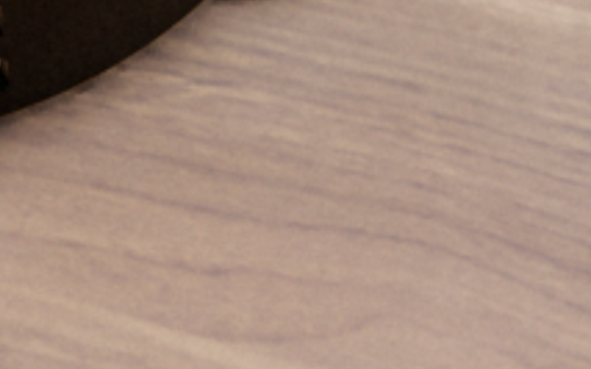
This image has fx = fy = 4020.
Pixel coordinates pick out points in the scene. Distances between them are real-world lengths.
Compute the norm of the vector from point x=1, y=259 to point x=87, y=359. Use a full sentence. As the crow flies, point x=1, y=259 to point x=87, y=359 is 3.2 centimetres.
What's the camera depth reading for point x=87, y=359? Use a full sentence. From the lens, point x=87, y=359 is about 81.7 centimetres away.
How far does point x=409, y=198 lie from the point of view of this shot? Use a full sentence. The camera is separated from point x=409, y=198 by 84.1 centimetres.
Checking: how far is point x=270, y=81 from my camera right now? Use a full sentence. The photo places point x=270, y=81 at a depth of 86.1 centimetres.
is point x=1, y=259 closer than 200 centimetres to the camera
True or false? true
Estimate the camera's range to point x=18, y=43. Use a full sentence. The distance between the lens and point x=18, y=43 is 83.8 centimetres.
